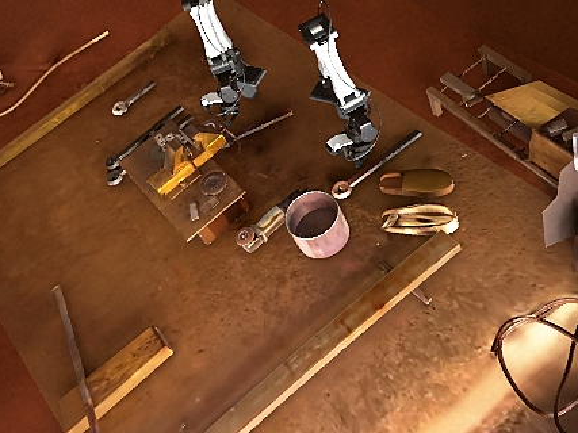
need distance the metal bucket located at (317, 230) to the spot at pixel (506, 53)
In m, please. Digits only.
0.94
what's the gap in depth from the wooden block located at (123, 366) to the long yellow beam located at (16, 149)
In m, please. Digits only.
0.87
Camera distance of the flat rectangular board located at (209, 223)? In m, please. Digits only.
2.63
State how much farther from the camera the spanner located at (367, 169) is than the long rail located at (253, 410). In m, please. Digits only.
0.39
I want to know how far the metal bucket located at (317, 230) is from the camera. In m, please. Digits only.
2.50
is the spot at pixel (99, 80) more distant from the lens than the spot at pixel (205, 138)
Yes
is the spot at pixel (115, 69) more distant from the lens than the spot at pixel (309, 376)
Yes
